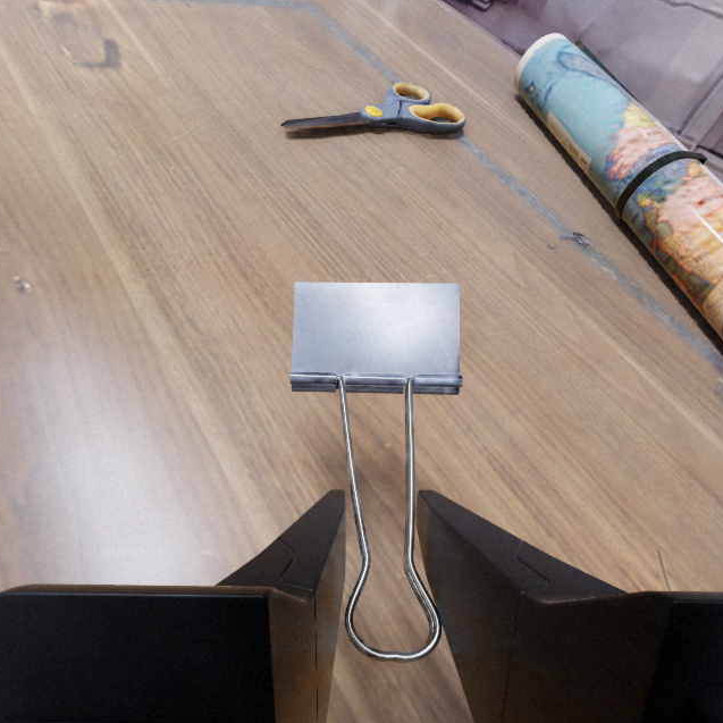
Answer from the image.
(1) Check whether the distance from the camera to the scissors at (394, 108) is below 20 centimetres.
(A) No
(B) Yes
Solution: (A) No
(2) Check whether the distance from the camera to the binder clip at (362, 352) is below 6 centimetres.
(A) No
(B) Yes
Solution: (A) No
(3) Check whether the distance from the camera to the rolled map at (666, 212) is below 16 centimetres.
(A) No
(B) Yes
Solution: (A) No
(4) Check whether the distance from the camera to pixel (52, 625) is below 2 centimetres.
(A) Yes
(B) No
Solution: (B) No
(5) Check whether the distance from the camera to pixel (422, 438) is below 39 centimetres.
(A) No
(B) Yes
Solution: (B) Yes
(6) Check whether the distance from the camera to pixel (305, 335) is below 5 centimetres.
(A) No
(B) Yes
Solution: (A) No
